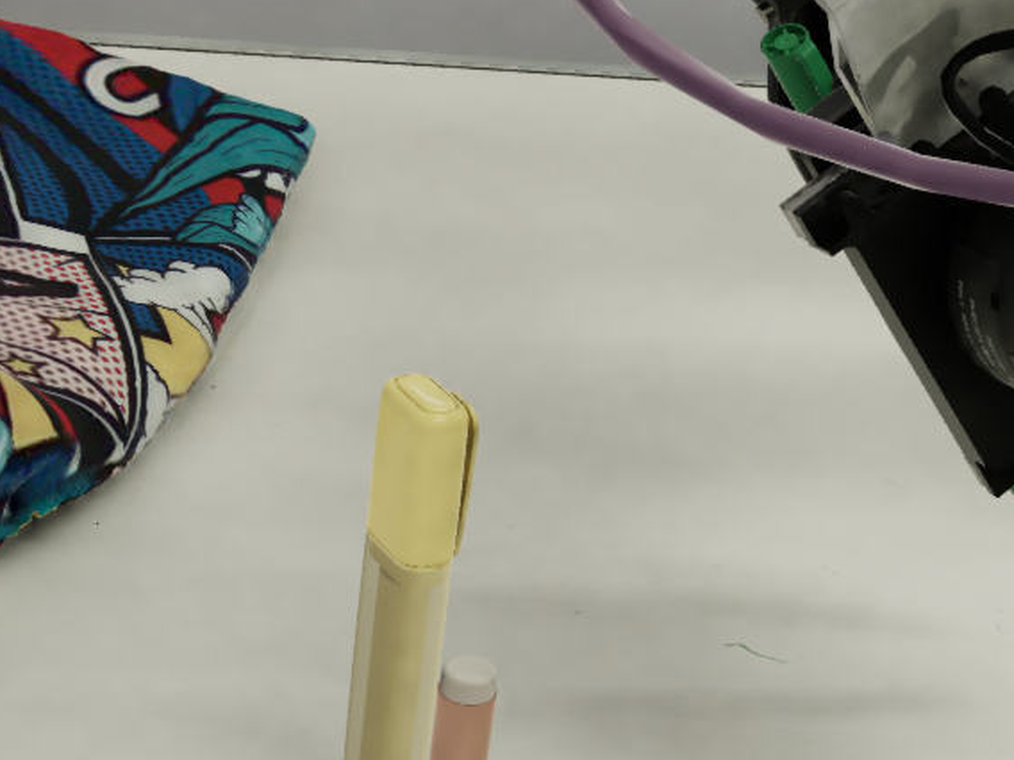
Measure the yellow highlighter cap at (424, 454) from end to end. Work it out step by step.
Real size ≈ 4.3 cm
Opposite edges: (408, 564), (435, 380)
Apparent size = √((435 − 408)² + (564 − 380)²) = 186 px
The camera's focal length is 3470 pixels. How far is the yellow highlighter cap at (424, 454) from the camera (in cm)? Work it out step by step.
Depth = focal length × real size ÷ apparent size = 3470 × 4.3 ÷ 186 = 80.2 cm
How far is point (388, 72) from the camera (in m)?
1.23
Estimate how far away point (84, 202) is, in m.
1.06
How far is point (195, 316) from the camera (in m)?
1.02
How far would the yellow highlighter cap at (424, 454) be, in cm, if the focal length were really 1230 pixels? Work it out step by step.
Depth = focal length × real size ÷ apparent size = 1230 × 4.3 ÷ 186 = 28.4 cm
